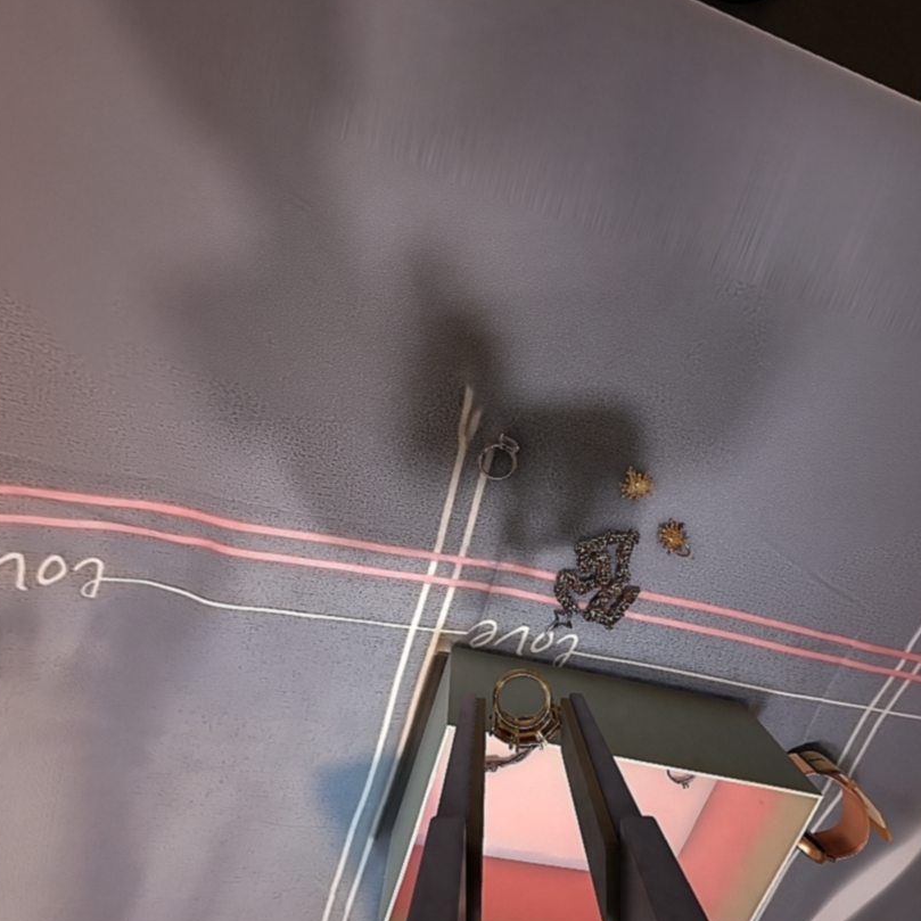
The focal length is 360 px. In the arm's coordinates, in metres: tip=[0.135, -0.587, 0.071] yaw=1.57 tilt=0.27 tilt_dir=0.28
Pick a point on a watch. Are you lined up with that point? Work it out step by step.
Watch: pixel (847, 827)
Spot straight below the gripper: (498, 577)
Offset right in the picture ≈ 0.234 m
Offset up in the picture ≈ -0.184 m
Picture right, in the arm's axes = (cos(yaw), sin(yaw)) = (cos(1.57), sin(1.57)) = (0.001, 1.000)
Picture up, in the arm's axes = (-sin(yaw), cos(yaw)) = (-1.000, 0.001)
Move = offset right · picture right + offset up · picture up = 0.234 · (0.001, 1.000) + (-0.184) · (-1.000, 0.001) = (0.184, 0.234) m
New position = tip + move = (0.135, -0.587) + (0.184, 0.234) = (0.319, -0.353) m
Length of the move = √(0.184² + 0.234²) = 0.298 m
Lined up (within 0.02 m)? 0.298 ≥ 0.02, so no
